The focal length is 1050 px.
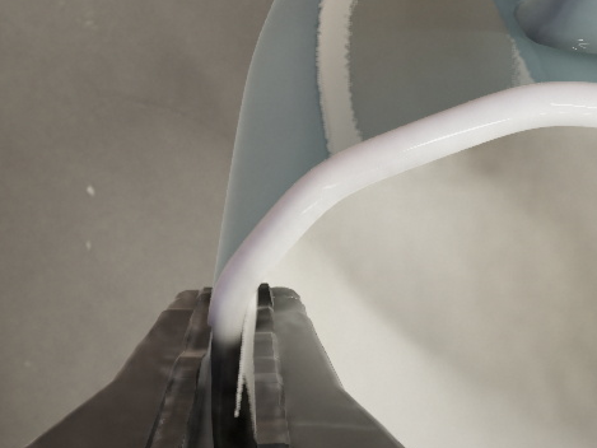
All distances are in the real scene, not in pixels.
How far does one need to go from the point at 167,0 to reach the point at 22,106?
0.179ft

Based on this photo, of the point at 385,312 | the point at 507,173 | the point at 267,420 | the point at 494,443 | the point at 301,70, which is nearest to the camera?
the point at 267,420

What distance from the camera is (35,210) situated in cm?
31.8

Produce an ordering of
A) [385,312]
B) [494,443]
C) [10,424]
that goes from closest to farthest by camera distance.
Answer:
[494,443] < [385,312] < [10,424]

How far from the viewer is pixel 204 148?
1.069 feet

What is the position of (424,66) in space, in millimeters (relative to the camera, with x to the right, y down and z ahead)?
(14, -18, 120)

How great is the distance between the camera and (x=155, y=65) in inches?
12.75

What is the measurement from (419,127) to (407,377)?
0.270 ft

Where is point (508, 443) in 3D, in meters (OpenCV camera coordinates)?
(0.034, 0.036, 0.172)

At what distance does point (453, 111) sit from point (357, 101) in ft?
0.050

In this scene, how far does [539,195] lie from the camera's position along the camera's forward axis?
0.211 meters

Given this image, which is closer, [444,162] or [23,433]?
[444,162]

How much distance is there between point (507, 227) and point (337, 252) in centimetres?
3.6

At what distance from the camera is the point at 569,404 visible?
6.85 inches

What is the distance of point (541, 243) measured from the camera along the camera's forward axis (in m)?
0.203

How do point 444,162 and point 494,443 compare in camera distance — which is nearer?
point 494,443

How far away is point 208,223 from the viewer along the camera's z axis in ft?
1.068

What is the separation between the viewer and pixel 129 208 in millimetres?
322

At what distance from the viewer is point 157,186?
32.4 centimetres

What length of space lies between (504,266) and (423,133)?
10.0 cm

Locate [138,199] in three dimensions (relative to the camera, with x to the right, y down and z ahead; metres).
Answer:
(-0.049, -0.008, 0.323)

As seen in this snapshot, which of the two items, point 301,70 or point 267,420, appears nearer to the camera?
point 267,420

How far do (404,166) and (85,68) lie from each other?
0.228 metres
